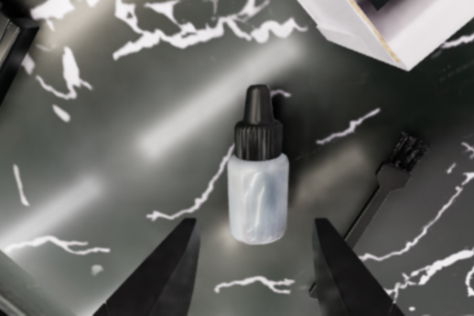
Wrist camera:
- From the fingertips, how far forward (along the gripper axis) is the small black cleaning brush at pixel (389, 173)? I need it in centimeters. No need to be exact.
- 2 centimeters
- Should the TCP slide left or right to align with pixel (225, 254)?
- left
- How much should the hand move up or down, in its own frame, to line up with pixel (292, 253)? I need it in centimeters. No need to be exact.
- down: 3 centimeters
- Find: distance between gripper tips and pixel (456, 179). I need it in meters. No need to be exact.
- 0.08 meters
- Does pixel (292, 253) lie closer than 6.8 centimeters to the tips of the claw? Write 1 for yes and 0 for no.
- 1
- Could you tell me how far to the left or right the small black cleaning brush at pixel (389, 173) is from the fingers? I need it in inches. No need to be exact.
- right: 2 inches
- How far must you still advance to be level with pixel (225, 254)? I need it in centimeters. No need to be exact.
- 2 centimeters
